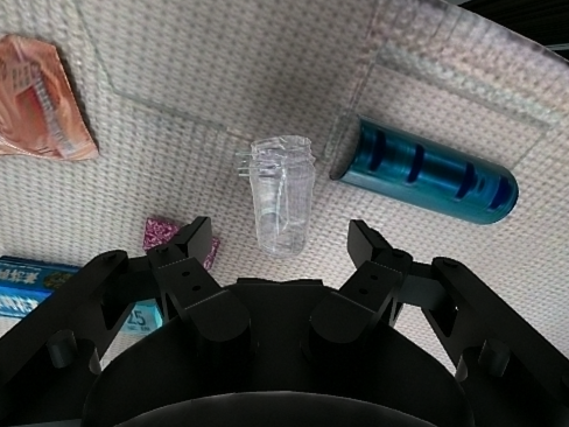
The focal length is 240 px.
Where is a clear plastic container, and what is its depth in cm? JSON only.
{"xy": [278, 163], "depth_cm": 19.4}
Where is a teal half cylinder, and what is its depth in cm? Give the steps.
Position in the image: (437, 170)
Edge pixels: (417, 206), (438, 143)
Size in pixels = √((438 - 417)² + (206 - 143)²) = 66 px
True size ≈ 6.4 cm
Distance from the camera = focal length · true size / size in pixels = 240 · 6.4 / 66 = 23.3 cm
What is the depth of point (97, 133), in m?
0.24
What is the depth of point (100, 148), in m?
0.25
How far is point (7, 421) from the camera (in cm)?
4.9
